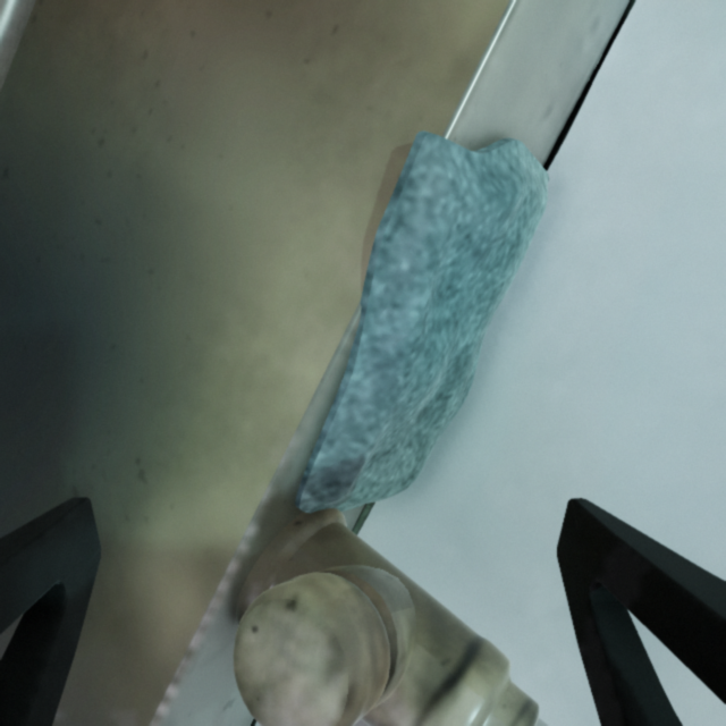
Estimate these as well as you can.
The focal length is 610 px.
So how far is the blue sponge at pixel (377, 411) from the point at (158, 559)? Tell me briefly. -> It comes to 8.5 centimetres.
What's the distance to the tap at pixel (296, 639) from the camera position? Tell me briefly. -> It's about 15.1 centimetres away.
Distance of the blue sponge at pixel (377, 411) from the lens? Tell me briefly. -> That's 18.5 centimetres.
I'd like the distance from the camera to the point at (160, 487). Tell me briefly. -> It's about 19.7 centimetres away.
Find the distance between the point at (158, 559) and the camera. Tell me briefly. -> Around 19.6 centimetres.
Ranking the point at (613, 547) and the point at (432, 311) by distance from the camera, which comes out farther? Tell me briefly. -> It would be the point at (432, 311).
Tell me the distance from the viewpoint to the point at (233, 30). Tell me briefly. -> 19.8 centimetres, roughly.
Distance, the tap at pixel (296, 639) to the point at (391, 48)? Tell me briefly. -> About 16.0 centimetres, straight-line.
